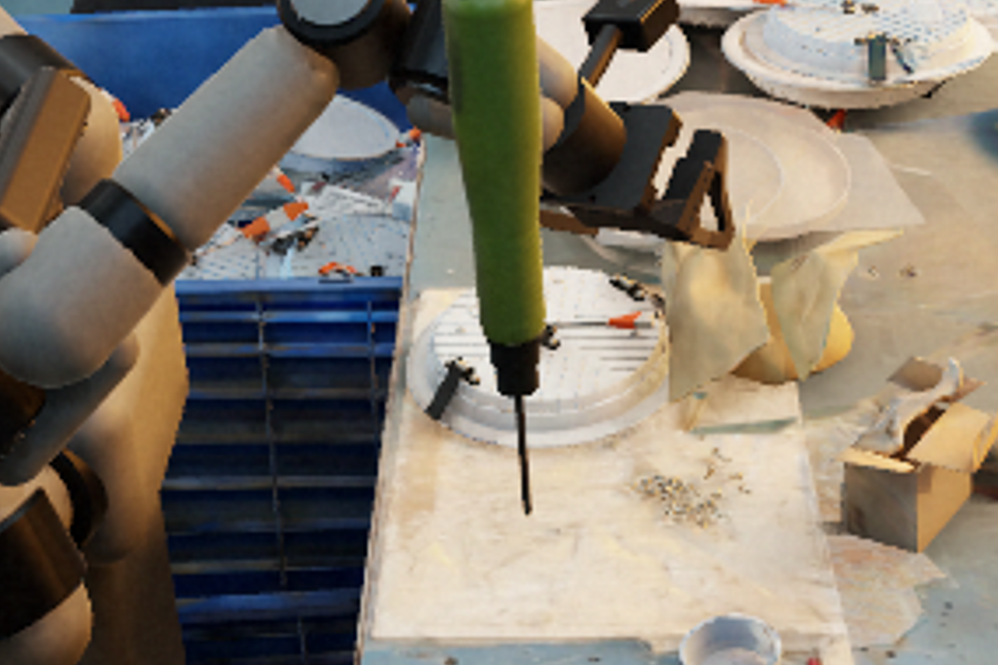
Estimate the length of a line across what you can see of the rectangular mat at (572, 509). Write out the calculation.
True size ~ 30.7 cm
Edge pixels: (392, 488), (906, 549)
Apparent size = sqrt((906 - 392)**2 + (549 - 488)**2) = 518 px
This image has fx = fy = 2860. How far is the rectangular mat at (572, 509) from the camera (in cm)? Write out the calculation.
Depth = focal length * true size / apparent size = 2860 * 30.7 / 518 = 169.5 cm
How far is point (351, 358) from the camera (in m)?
2.258
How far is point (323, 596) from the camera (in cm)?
234.9
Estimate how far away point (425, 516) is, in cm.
166.9
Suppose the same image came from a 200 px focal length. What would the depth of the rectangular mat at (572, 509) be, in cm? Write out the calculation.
Depth = focal length * true size / apparent size = 200 * 30.7 / 518 = 11.9 cm
